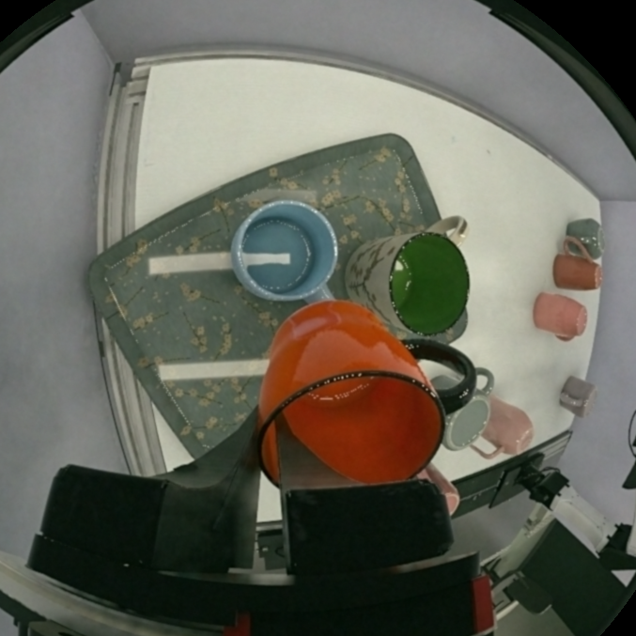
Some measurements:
- Before the grasp: does the light blue mug @ x=302, y=253 fit within a 6 cm grip aperture? Write 1 for yes and 0 for no.
- 0
- Compute the depth of the greyish-mauve mug @ x=570, y=396 in camera coordinates. Report lengths in cm. Reply in plain English.
- Roughly 48.9 cm from the viewpoint.
- How far back from the lens is the cream mug @ x=414, y=295? Report lengths in cm. Reply in plain English.
- It's roughly 34.4 cm from the lens.
